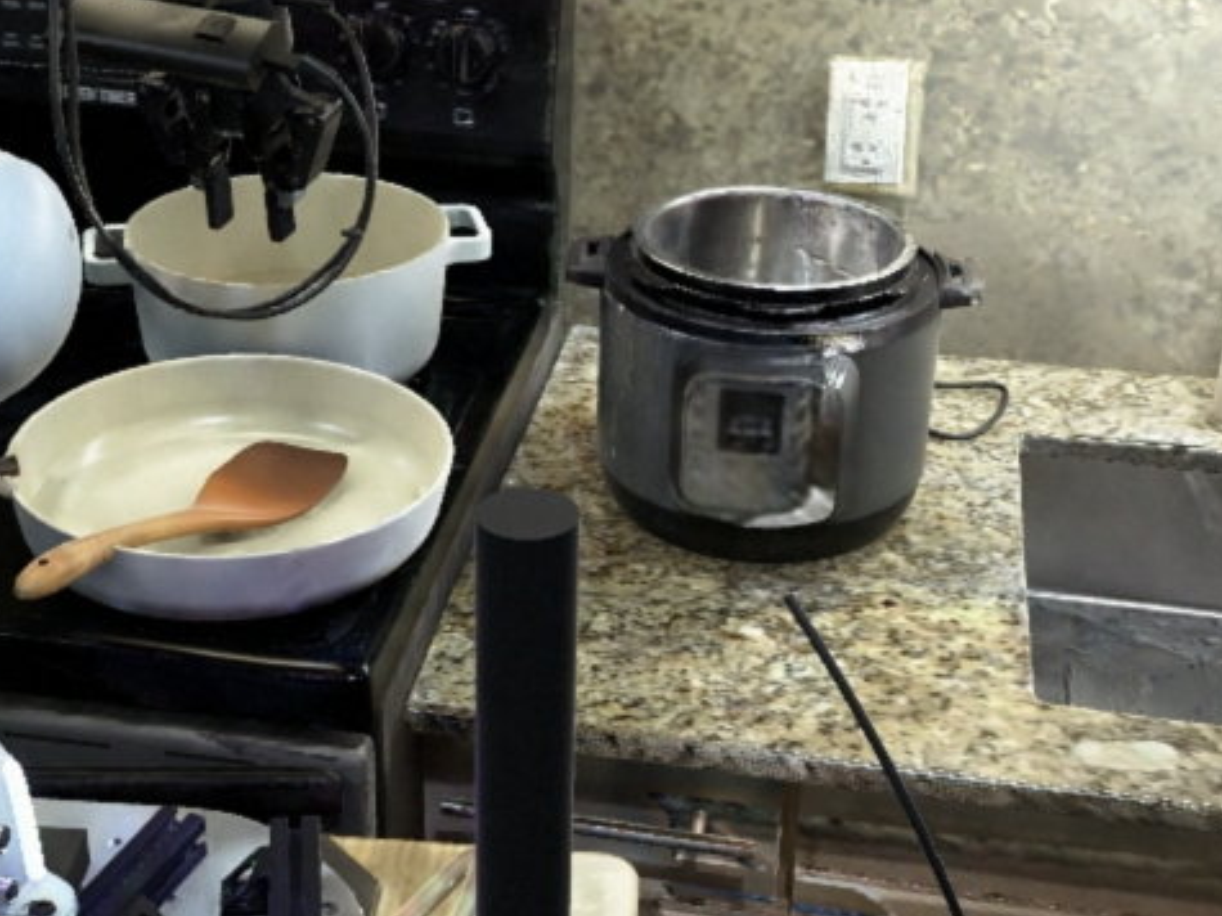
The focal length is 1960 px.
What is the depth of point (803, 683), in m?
1.261
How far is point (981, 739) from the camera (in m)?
1.208
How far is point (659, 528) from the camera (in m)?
1.402
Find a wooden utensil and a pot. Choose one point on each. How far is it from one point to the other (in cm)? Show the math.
Wooden utensil: pixel (299, 482), depth ~ 133.6 cm
Pot: pixel (770, 256), depth ~ 150.0 cm
Gap across the image ~ 37.9 cm
Depth gap = 150.0 - 133.6 = 16.4 cm
Total distance = sqrt(gap across the image**2 + depth gap**2) = sqrt(37.9**2 + 16.4**2) = 41.3 cm
